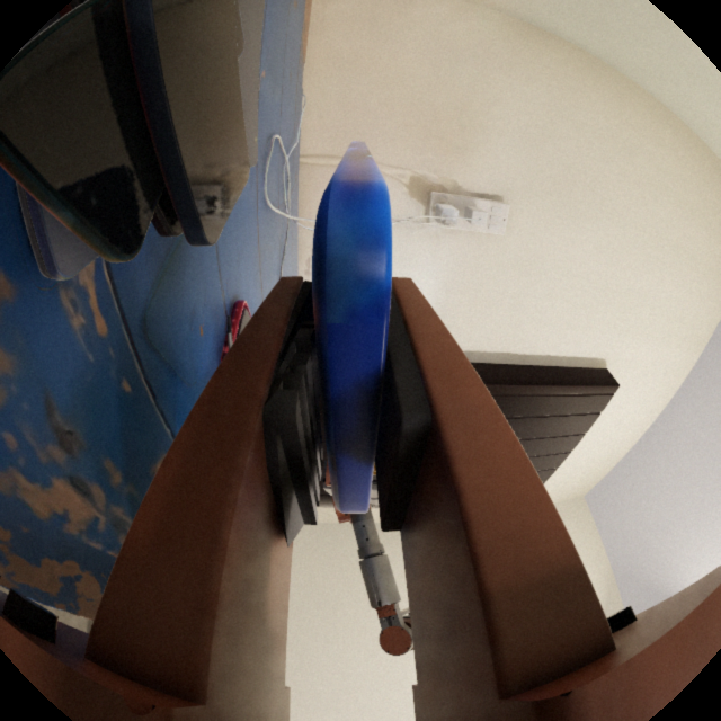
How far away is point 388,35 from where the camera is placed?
435 millimetres

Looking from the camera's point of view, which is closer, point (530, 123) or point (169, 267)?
point (169, 267)

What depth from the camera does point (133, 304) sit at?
13.4 cm

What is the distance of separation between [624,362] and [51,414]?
5.347 ft

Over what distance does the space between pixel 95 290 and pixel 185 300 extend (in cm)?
9.5

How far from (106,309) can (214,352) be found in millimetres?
150

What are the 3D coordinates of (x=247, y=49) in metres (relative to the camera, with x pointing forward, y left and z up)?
(0.151, 0.088, 0.243)

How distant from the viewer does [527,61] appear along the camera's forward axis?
44.5 cm

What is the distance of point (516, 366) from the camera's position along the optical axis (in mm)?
1039

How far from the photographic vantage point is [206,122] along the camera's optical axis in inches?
3.60

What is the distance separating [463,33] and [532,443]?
142.9cm

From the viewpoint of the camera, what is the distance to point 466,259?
803 millimetres

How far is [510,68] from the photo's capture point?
1.527 feet

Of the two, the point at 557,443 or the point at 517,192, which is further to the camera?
the point at 557,443

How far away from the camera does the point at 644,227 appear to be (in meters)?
0.694

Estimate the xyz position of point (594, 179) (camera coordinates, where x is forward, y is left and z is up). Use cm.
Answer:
(62.7, -66.4, 51.4)

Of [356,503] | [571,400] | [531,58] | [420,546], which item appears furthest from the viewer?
[571,400]
